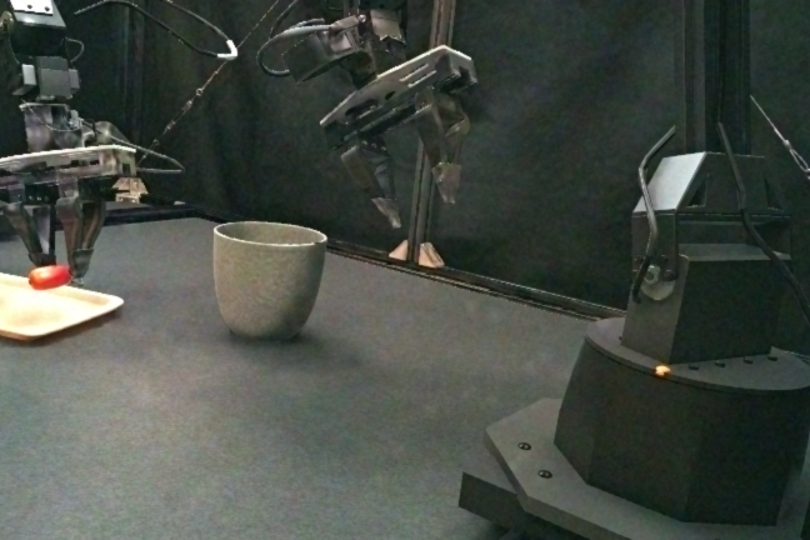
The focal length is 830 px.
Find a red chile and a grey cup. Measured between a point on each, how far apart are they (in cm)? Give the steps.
Red chile: pixel (50, 281), depth ≈ 73.0 cm
Grey cup: pixel (286, 263), depth ≈ 73.3 cm
Offset in the image plane ≈ 20.7 cm
Depth offset = 73.3 - 73.0 = 0.3 cm
Distance = √(offset in the image plane² + depth offset²) = √(20.7² + 0.3²) = 20.7 cm
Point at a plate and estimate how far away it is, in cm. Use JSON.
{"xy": [33, 314], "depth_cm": 77.8}
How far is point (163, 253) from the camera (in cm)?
108.0
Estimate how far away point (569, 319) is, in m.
0.957
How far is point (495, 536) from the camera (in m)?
0.478
